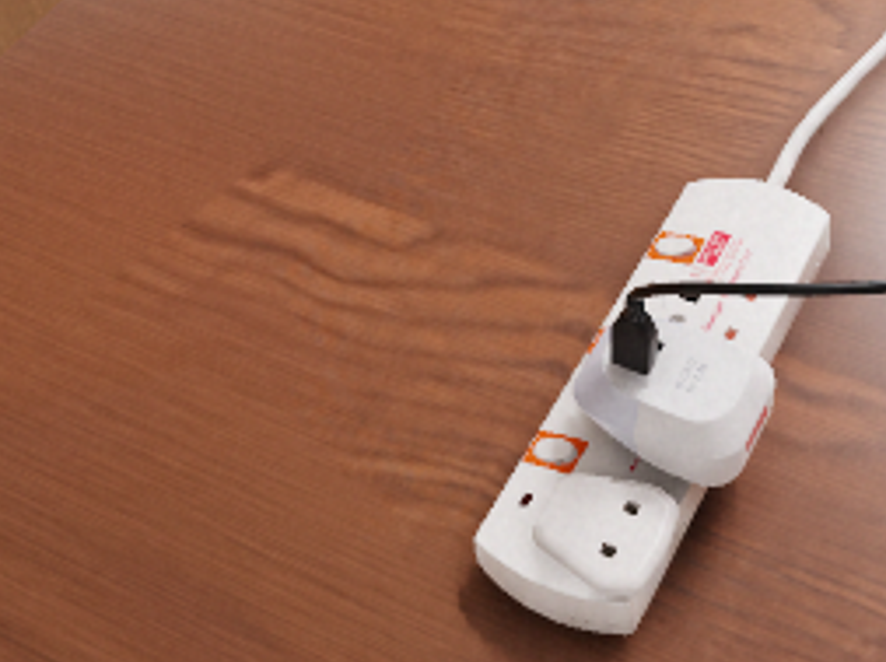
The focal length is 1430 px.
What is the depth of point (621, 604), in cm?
49.9
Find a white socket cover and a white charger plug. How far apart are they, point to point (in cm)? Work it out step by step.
White socket cover: at (607, 527), depth ≈ 51.1 cm
White charger plug: at (705, 436), depth ≈ 50.3 cm
Difference across the image ≈ 4.8 cm
Depth difference = 51.1 - 50.3 = 0.8 cm
Straight-line distance = √(difference across the image² + depth difference²) = √(4.8² + 0.8²) = 4.9 cm
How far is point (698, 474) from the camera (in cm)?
51.5
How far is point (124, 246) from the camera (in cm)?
65.2
